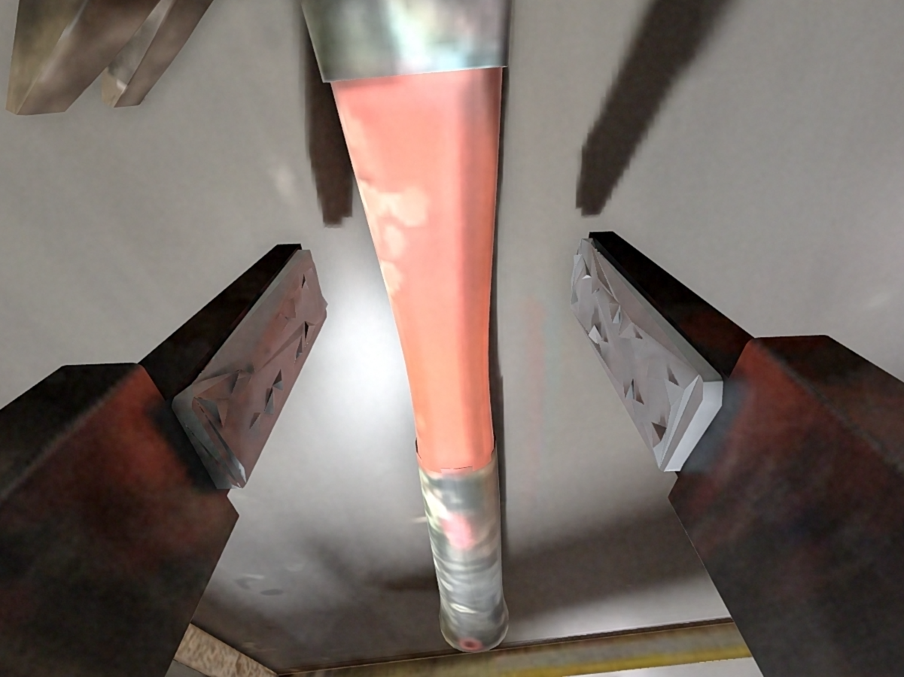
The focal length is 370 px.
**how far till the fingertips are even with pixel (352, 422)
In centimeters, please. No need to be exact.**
2cm.

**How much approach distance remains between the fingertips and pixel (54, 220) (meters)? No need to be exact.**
0.02m.

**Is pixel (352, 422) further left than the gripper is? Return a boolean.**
True

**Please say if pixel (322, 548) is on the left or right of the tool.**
Left.

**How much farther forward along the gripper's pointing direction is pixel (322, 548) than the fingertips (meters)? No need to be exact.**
0.02m.

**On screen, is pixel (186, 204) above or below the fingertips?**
Above.

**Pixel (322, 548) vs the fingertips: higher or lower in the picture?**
Lower.

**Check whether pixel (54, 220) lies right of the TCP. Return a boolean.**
False

